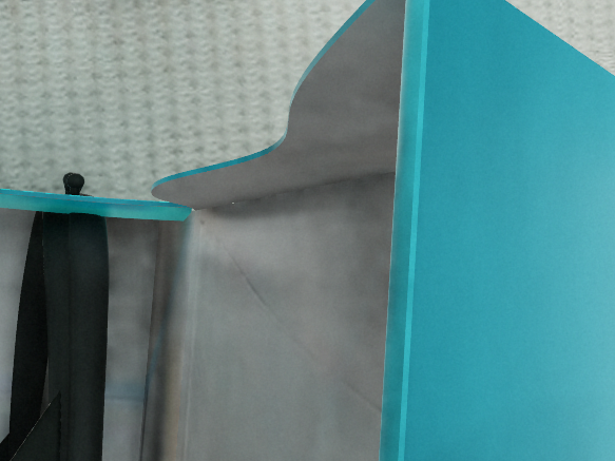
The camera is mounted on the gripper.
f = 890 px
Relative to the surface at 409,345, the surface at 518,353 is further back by 25 mm.
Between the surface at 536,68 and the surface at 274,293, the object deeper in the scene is the surface at 274,293.
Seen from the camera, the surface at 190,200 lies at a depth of 328 mm.
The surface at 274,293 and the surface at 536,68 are 174 mm apart.
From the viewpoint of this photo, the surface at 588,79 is 166 mm away.
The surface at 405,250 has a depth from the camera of 118 mm.
